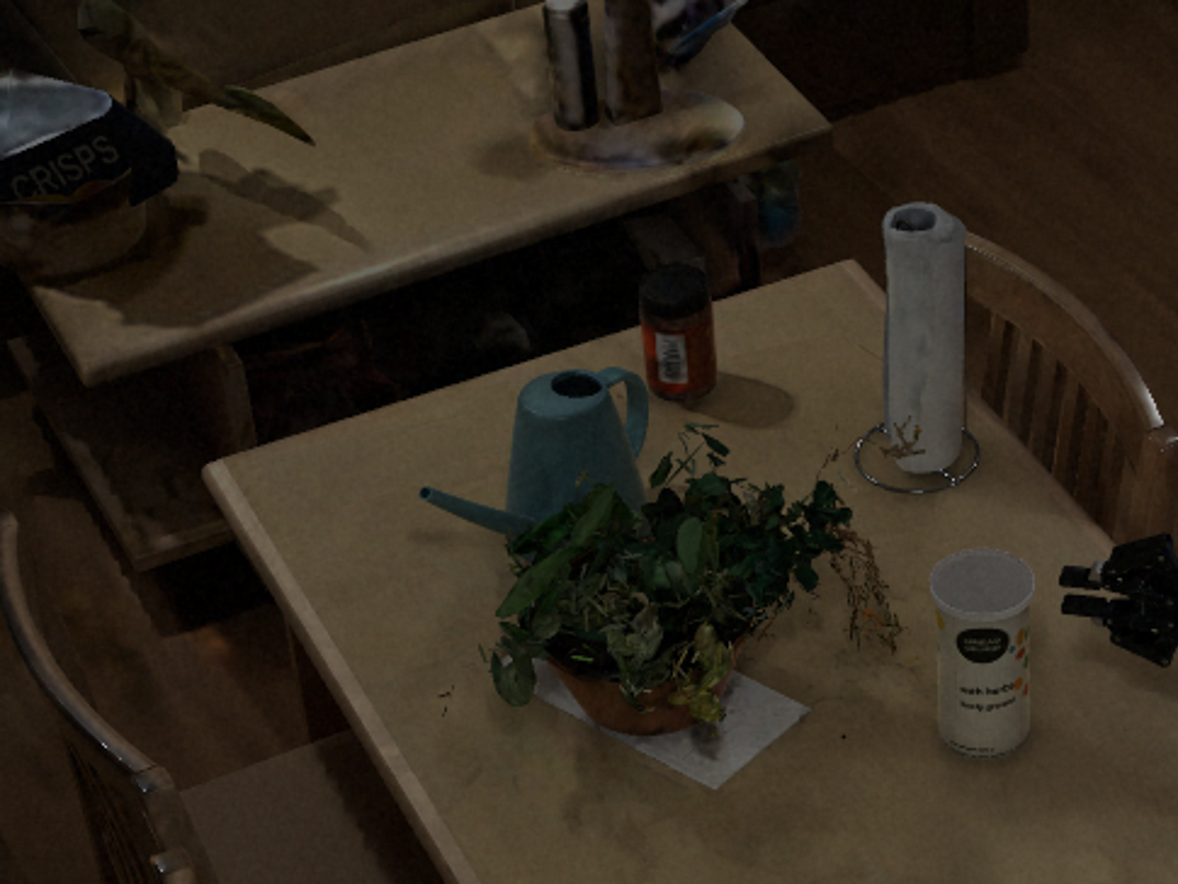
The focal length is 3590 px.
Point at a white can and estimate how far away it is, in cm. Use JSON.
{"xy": [967, 659], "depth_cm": 321.0}
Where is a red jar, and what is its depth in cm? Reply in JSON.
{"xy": [678, 355], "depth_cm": 369.2}
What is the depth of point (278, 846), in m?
3.676
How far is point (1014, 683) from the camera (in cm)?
323.8
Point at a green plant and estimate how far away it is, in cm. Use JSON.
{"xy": [579, 574], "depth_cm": 331.2}
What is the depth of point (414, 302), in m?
4.837
